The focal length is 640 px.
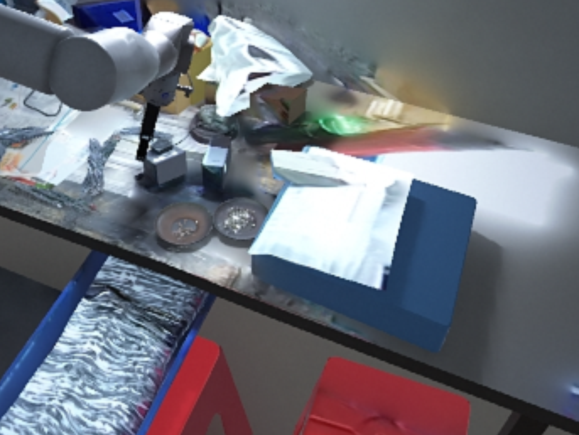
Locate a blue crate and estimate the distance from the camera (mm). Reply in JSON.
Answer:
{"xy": [56, 319], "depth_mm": 1217}

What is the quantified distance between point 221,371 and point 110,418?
0.271 m

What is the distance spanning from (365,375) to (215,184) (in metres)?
0.492

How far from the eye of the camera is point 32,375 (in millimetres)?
1172

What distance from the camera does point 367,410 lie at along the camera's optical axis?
119.3 cm

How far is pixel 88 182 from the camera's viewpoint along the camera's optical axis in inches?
52.67

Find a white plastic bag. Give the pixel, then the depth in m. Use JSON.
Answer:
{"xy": [230, 66], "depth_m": 1.474}

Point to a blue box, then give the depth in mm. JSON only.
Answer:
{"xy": [380, 270], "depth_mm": 1067}

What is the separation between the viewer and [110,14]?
1.462 meters

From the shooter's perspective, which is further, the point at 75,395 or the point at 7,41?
the point at 75,395

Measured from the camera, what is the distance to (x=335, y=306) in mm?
1134

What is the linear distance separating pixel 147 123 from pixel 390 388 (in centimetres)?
68.1

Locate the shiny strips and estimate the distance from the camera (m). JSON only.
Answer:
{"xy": [88, 327], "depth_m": 1.231}

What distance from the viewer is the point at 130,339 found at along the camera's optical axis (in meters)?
1.228

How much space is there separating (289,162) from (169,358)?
44.4cm

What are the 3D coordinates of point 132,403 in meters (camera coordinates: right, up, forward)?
(-0.282, -0.336, 1.134)

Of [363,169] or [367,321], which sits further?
[363,169]

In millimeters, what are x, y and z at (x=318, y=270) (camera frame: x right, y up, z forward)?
(49, -92, 1106)

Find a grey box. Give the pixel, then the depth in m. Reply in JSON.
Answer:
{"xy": [162, 159], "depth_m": 1.323}

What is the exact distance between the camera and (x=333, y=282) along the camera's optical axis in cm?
109.4

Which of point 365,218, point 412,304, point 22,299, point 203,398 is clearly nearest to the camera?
point 412,304

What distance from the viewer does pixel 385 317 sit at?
1.093m
